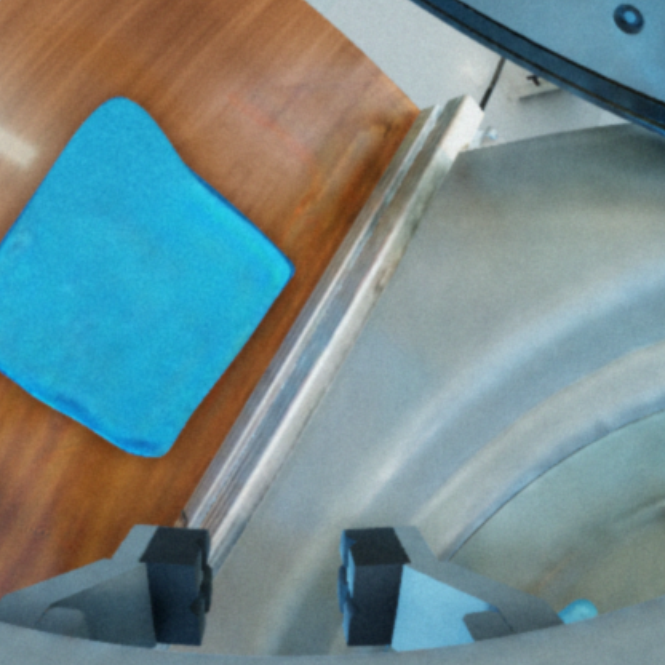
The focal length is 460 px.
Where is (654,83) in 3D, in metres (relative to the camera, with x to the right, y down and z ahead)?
(0.075, -0.058, 0.079)

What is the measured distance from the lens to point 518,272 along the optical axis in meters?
0.14

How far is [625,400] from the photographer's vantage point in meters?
0.12

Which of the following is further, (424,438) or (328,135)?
(328,135)

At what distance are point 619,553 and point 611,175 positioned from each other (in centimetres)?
16.3

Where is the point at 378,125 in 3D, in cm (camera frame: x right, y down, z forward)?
(2.7, -11.2, 23.5)

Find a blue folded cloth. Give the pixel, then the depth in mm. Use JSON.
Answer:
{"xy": [106, 283], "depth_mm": 164}

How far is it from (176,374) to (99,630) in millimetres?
137

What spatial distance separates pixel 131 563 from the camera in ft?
0.20

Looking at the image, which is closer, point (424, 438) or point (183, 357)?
point (424, 438)

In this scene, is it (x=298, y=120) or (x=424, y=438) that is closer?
(x=424, y=438)

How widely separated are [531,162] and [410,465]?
12.6 centimetres

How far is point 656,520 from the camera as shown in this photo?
0.17 m

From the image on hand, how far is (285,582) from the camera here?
0.14 metres

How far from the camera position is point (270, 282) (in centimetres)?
20.3

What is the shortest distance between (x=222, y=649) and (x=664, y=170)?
22.3 cm

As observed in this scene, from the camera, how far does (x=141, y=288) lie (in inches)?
6.77

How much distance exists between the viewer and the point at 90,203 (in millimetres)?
157
